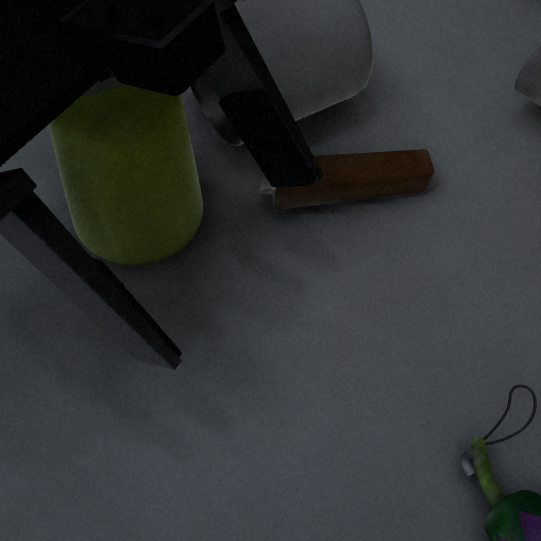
> Which of the point at column 190, row 352 and the purple plush eggplant keychain at pixel column 521, row 535 is at the front, depth-wise?
purple plush eggplant keychain at pixel column 521, row 535
> Tell me how far it is between the purple plush eggplant keychain at pixel column 521, row 535 and the point at column 406, row 132. [cm] Number only.
22.3
> What's farther from the viewpoint: the point at column 13, row 199 or the point at column 406, row 132?
point at column 406, row 132
> Does the point at column 148, row 383 fall at a range of less than 50 cm from the camera?
Yes.
> The point at column 463, row 13 nearer to the lens than the point at column 165, row 434?
No.
